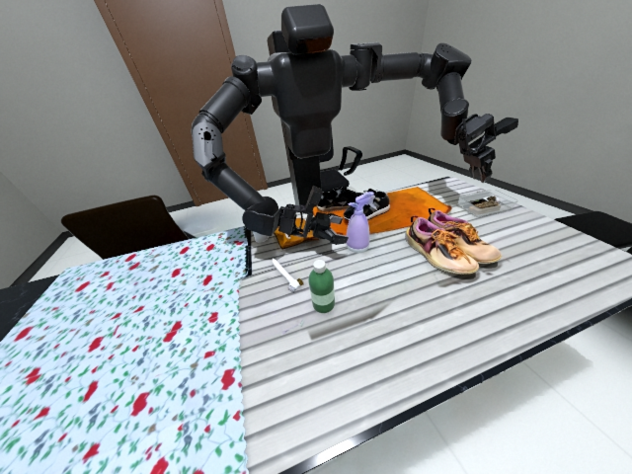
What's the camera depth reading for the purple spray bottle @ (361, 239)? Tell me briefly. Depth: 719 millimeters.
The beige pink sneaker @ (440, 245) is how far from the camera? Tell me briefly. Estimated at 650 millimeters.
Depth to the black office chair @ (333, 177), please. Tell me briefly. Roughly 2133 millimeters from the viewpoint.
